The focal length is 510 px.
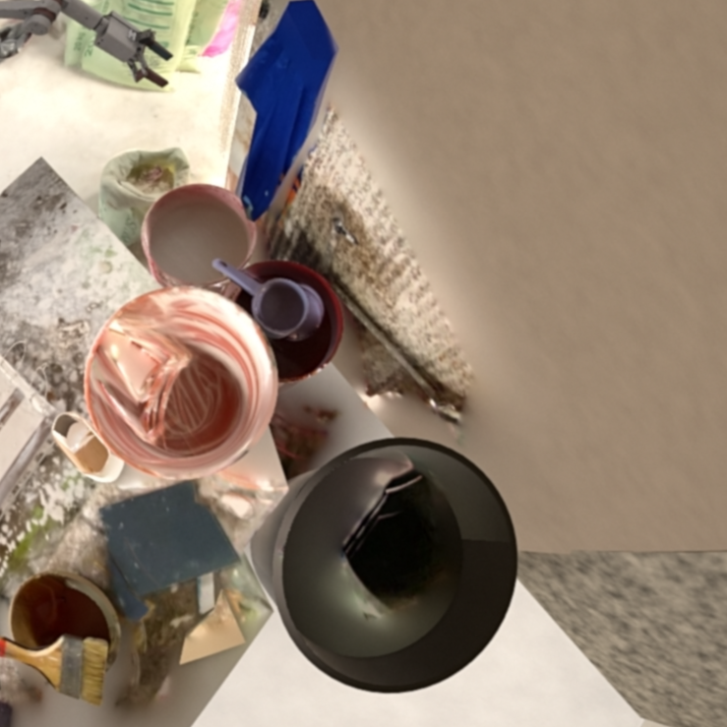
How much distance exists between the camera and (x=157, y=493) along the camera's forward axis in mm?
713

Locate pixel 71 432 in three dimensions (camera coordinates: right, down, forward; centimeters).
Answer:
(-44.7, 10.5, 69.2)

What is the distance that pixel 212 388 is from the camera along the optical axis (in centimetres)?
78.4

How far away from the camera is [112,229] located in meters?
1.40

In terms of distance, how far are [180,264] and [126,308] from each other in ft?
2.25

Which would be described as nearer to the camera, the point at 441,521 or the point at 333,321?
the point at 441,521

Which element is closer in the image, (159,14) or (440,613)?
(440,613)

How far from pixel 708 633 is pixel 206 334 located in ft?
4.37

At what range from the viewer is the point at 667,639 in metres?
1.12

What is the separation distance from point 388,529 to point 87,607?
0.67 m

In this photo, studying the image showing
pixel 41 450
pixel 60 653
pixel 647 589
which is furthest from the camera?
pixel 647 589

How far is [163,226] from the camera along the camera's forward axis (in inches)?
49.93

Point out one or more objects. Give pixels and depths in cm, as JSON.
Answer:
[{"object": "lilac plastic scoop", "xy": [270, 300], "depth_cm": 120.7}, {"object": "pink bucket", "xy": [171, 398], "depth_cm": 75.8}, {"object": "large black container", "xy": [403, 607], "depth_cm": 106.6}, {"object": "dark blue square", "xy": [151, 524], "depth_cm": 69.7}]

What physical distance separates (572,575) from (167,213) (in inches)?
59.96

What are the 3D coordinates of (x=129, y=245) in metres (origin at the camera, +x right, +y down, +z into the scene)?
(-0.723, -0.364, 1.440)

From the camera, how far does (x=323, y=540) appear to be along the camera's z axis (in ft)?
3.46

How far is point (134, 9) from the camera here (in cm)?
139.7

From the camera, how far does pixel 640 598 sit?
1106mm
